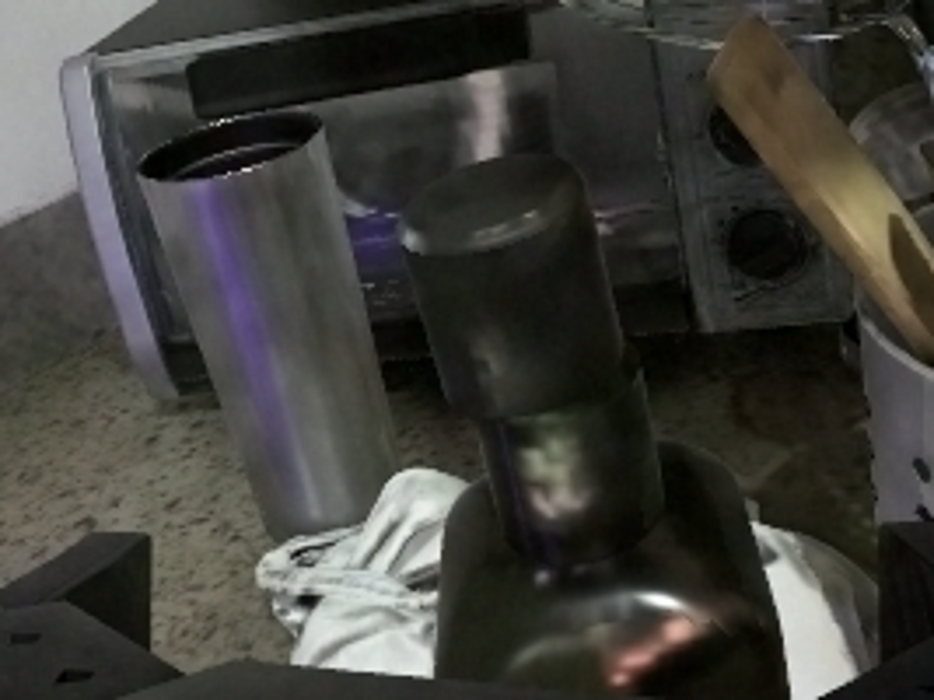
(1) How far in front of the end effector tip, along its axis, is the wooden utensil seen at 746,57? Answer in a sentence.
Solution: Depth-wise, along the approach, the wooden utensil seen at 746,57 lies in front of the fingers by 10.1 centimeters.
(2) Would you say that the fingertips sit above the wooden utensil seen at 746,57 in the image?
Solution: No.
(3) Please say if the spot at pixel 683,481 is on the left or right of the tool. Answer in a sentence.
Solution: To bring the tool in line with the spot at pixel 683,481, nudge it right.
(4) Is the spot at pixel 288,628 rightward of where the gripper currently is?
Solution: No.
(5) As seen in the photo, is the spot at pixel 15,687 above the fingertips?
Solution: No.
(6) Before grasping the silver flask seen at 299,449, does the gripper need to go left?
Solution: Yes.
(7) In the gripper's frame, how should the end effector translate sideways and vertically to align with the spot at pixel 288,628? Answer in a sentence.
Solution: The in-plane displacement from the gripper axis to the spot at pixel 288,628 amounts to 10.2 centimeters left and 10.6 centimeters down.
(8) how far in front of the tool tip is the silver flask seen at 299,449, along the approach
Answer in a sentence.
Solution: Along the tool axis, the silver flask seen at 299,449 sits beyond the tool tip by 36.8 centimeters.
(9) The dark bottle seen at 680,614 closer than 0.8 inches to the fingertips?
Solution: No.
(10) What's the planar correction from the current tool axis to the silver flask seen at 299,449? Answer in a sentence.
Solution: Aligning the claw with the silver flask seen at 299,449 in the gripper's own frame takes 10.1 centimeters left and 3.3 centimeters down.
